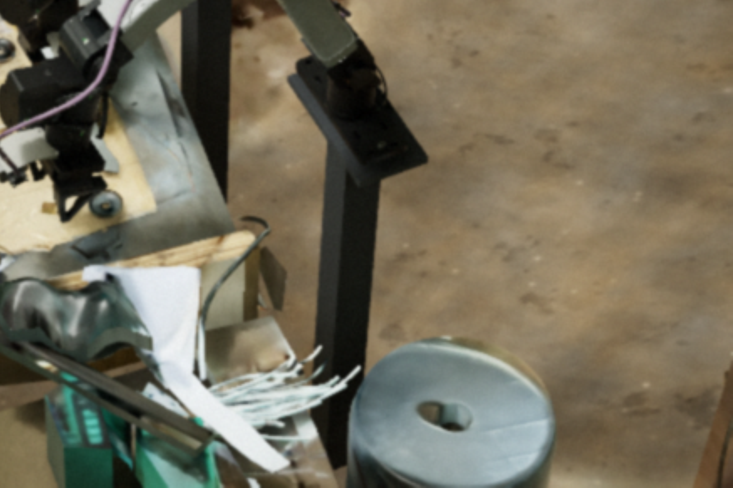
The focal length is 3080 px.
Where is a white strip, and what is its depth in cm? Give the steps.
Pixel: (195, 394)
Endpoints: (157, 363), (279, 469)
Size in pixels = √((279 - 157)² + (469 - 363)²) = 162 px
Real size ≈ 19.9 cm
Depth = focal length × real size / size in pixels = 3080 × 19.9 / 162 = 378.3 cm
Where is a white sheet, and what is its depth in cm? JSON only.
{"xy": [158, 301], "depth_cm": 380.1}
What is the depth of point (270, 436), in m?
3.781
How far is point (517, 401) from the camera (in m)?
4.255
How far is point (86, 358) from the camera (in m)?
3.740
